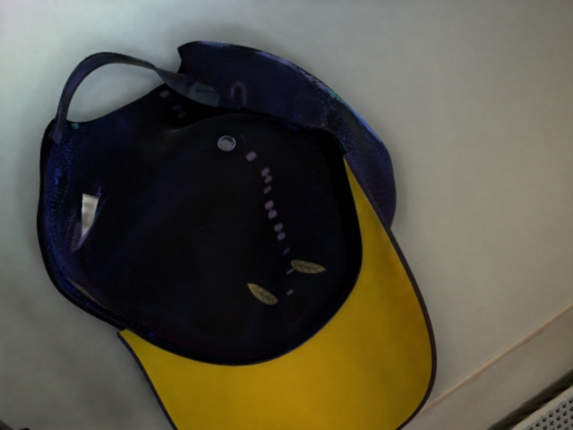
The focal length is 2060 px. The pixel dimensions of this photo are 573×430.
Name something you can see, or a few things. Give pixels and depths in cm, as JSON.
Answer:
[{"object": "navy cap", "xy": [289, 226], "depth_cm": 119.1}]

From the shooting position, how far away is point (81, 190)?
121.2cm

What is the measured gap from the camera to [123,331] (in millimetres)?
1161

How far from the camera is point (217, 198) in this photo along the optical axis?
3.829 ft

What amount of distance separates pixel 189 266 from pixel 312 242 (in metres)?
0.071

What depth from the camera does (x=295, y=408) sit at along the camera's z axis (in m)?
1.143

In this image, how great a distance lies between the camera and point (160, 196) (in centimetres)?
117.2

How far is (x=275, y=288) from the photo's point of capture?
3.850 ft

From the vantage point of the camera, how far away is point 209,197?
1167mm

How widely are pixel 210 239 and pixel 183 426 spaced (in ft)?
0.361

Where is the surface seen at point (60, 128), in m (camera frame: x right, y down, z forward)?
(-0.132, -0.051, 1.208)

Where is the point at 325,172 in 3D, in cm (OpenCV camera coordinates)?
(2.2, -2.4, 117.2)

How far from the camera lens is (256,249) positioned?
1183 mm

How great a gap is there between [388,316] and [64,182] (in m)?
0.217

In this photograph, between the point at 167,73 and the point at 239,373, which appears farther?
the point at 167,73

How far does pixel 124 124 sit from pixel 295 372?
0.190 meters
